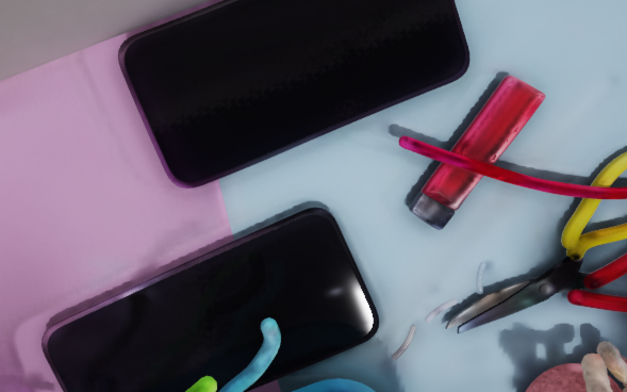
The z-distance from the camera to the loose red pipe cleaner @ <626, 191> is 26 centimeters.
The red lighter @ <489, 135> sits 25 centimeters from the camera.
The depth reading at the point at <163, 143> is 25 centimeters.
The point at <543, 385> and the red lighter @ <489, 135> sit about 14 centimeters from each other.
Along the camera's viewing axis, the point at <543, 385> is 28 centimeters out.
